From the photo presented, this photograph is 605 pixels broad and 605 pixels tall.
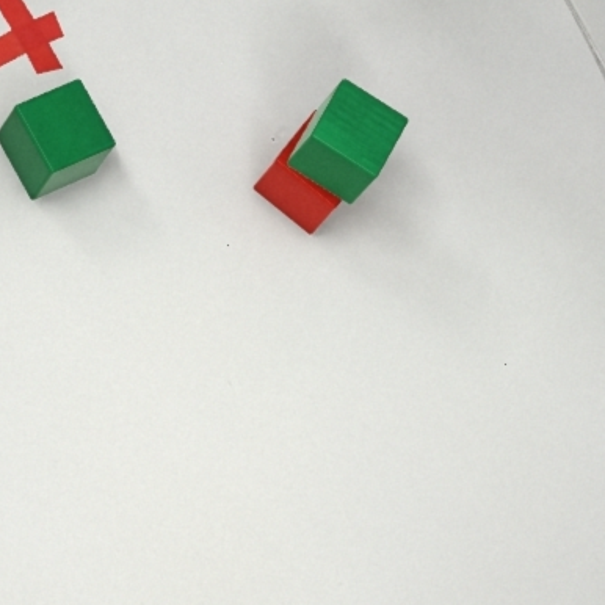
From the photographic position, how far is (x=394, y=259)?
8.385 feet

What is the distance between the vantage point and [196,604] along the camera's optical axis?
95.58 inches

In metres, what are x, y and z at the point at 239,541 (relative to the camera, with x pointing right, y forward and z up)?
(-0.040, 2.451, -0.149)

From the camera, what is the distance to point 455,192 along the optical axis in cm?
258.8

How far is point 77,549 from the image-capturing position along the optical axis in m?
2.414

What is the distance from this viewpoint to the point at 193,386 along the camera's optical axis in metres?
2.477

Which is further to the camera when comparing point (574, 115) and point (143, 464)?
point (574, 115)

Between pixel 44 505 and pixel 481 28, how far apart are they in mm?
472

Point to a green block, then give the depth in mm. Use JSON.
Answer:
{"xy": [336, 157], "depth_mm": 2459}

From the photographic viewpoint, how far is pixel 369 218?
8.398ft

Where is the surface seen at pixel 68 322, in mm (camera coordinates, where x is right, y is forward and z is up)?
(-147, 2463, -12)

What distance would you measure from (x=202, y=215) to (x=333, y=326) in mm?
110

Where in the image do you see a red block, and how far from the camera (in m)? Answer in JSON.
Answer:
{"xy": [295, 195], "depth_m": 2.512}

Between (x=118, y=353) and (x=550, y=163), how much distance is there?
1.129ft

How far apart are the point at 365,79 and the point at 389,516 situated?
0.302 m

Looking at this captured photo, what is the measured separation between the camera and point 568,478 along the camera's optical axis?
2.544 meters

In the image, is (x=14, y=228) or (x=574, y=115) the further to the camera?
(x=574, y=115)

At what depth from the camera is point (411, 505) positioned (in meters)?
2.500
